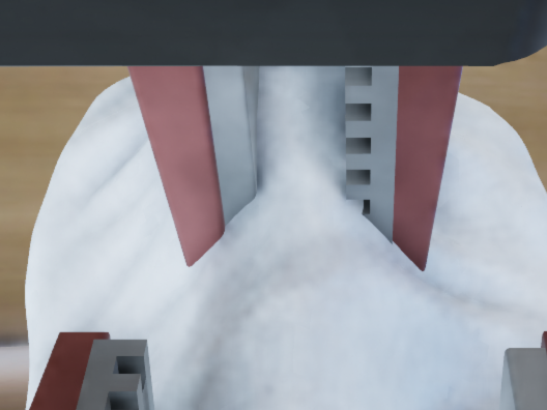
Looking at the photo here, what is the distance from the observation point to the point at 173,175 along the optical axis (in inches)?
4.23

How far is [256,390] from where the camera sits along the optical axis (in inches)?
3.89

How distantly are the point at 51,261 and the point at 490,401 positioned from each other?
1.84 inches

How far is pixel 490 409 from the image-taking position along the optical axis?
11.5 cm

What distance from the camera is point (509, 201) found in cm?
13.0

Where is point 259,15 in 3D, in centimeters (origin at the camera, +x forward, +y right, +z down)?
(3.9, 0.0, -0.6)

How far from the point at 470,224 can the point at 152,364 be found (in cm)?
3.5

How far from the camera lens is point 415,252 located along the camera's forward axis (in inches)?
4.52

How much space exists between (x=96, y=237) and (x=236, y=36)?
91 millimetres

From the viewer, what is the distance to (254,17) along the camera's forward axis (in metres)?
0.039

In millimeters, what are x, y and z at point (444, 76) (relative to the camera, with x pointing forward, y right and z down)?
(97, 13, -10)

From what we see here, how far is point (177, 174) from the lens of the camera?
10.7 cm

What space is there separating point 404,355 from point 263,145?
0.070 ft

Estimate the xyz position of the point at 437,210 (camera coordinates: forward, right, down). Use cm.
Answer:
(12.8, 1.6, 0.1)

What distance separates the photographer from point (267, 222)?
108 millimetres

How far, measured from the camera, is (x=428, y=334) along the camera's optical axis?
4.40 inches
